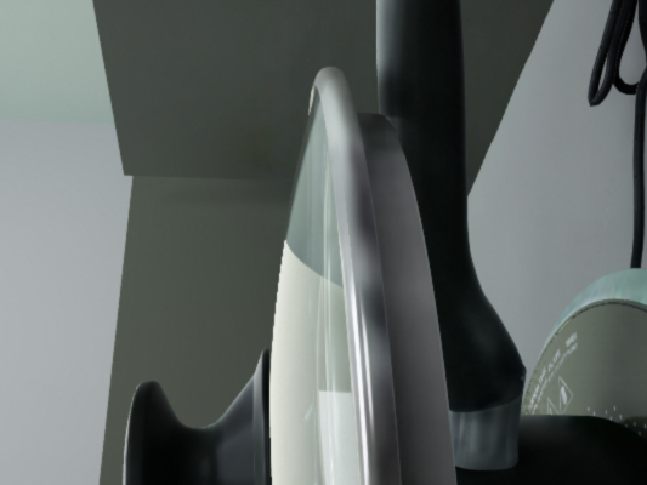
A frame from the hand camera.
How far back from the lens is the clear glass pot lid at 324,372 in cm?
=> 14.0
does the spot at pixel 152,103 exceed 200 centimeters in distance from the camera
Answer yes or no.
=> No
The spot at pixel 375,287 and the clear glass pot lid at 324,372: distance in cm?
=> 1.9
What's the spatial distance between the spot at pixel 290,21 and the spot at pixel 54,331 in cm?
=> 86.5
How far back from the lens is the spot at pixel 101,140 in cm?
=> 189.0
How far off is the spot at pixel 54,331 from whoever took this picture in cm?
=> 165.4
